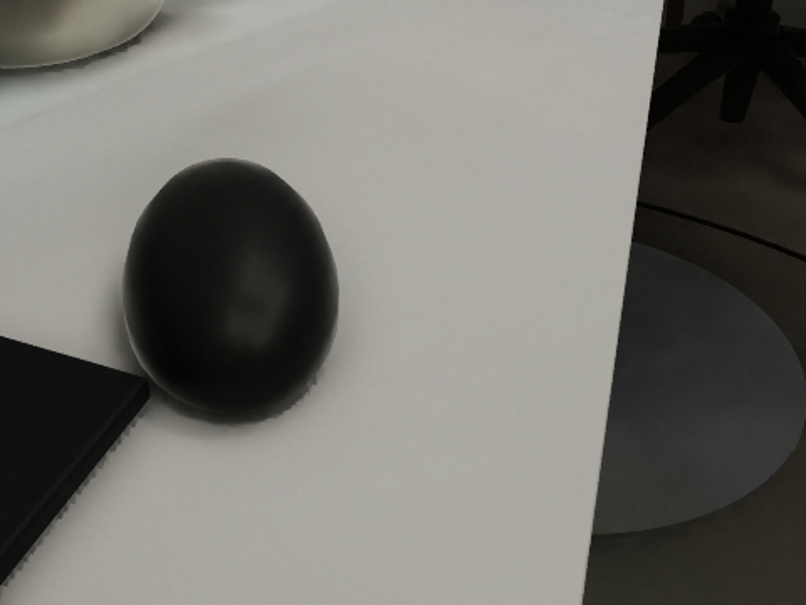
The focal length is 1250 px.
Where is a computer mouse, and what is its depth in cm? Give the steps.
Location: (202, 239)
Edge pixels: (120, 285), (338, 285)
Size in the image = 338 - 120 = 218 px
Real size ≈ 6.1 cm
Depth = focal length · real size / size in the image = 1250 · 6.1 / 218 = 35.0 cm
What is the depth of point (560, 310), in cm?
35.8
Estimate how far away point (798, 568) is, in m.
1.241
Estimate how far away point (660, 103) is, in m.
1.812
